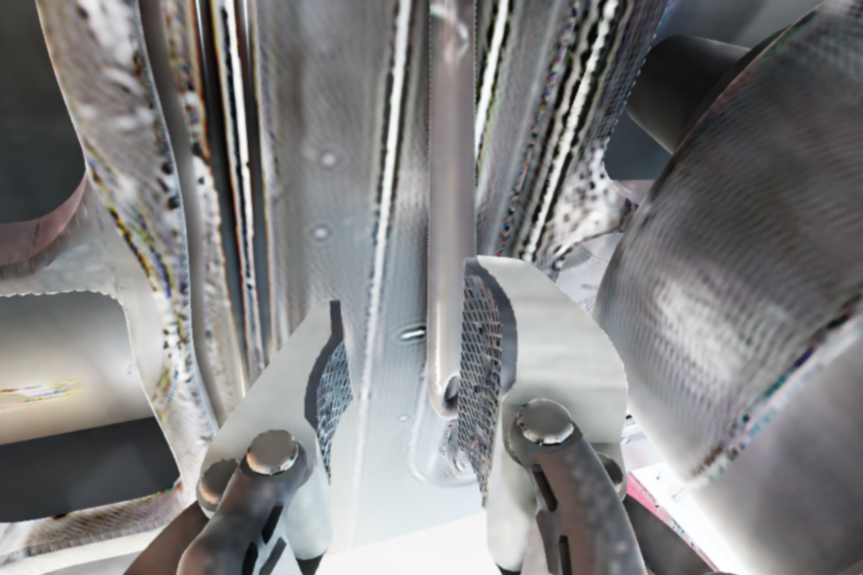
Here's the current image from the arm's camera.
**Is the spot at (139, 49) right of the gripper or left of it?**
Left

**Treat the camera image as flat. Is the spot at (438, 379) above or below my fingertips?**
Below

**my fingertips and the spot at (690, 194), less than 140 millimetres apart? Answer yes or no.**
Yes

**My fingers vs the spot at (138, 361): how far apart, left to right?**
77 millimetres left

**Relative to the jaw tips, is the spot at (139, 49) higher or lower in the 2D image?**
Higher

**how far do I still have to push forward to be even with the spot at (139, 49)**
17 millimetres

